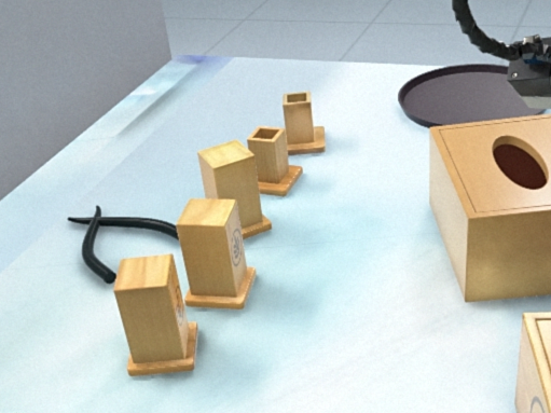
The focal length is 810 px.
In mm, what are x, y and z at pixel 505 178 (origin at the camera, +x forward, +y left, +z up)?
(677, -189, 23)

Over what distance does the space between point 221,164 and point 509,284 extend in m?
0.275

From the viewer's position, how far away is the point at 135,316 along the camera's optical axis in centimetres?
61.1

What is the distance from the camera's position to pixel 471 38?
500mm

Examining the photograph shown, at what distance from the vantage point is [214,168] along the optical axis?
74.6 centimetres

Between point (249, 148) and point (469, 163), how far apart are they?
0.797 feet

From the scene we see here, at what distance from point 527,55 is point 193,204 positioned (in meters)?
0.303

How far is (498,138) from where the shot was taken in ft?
2.426

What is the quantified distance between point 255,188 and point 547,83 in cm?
31.4

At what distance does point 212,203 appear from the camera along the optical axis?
2.272ft

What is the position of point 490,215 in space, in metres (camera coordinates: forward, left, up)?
(0.633, -0.165, -0.007)

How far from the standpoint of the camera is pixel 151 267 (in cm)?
61.8

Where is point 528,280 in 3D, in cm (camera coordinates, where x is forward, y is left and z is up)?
(66.5, -20.5, -6.1)

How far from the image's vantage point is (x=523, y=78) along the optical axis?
0.542 meters

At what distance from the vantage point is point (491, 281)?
0.665m

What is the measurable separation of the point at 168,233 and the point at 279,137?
155 mm

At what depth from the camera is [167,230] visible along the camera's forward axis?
0.802m
